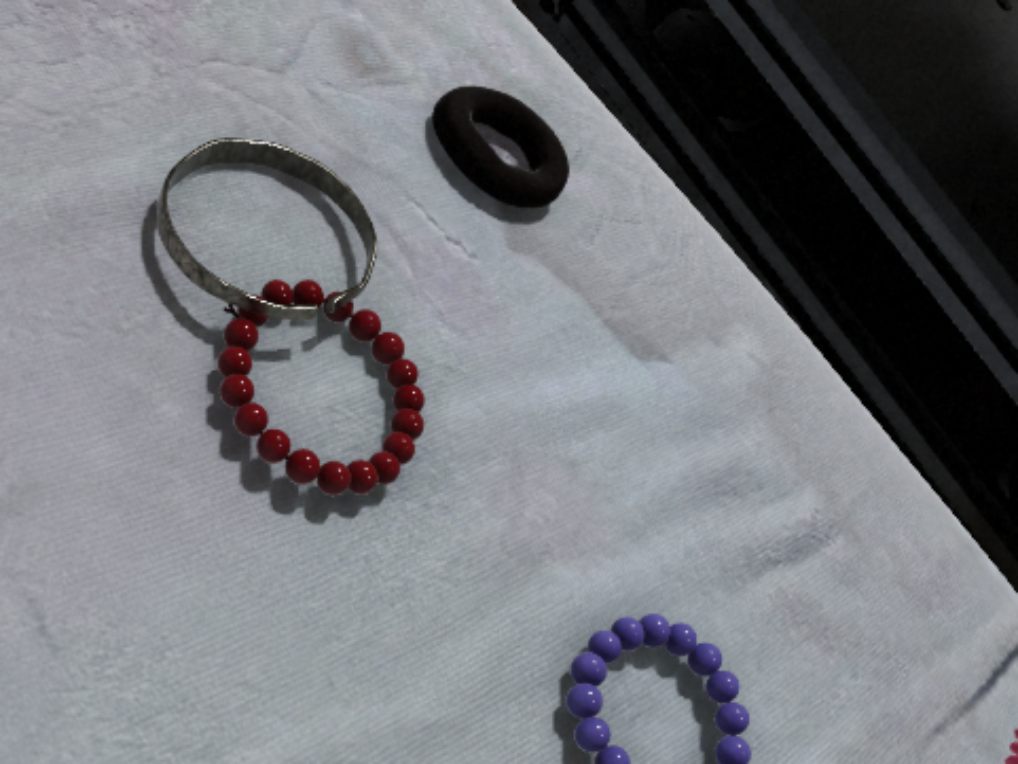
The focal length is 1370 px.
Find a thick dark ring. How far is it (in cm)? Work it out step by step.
Position in the image: (494, 108)
Edges: (447, 91), (555, 198)
Size in pixels = sqrt((555 - 447)^2 + (198 - 91)^2) = 152 px
Physical size: about 4.9 cm
Distance = focal length * physical size / size in pixels = 1370 * 4.9 / 152 = 44.2 cm
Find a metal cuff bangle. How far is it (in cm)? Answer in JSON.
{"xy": [307, 312], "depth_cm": 36.7}
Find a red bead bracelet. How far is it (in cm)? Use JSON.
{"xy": [405, 377], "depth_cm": 37.9}
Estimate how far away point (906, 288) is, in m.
0.857
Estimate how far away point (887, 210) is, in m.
0.712
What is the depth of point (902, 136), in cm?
69.1
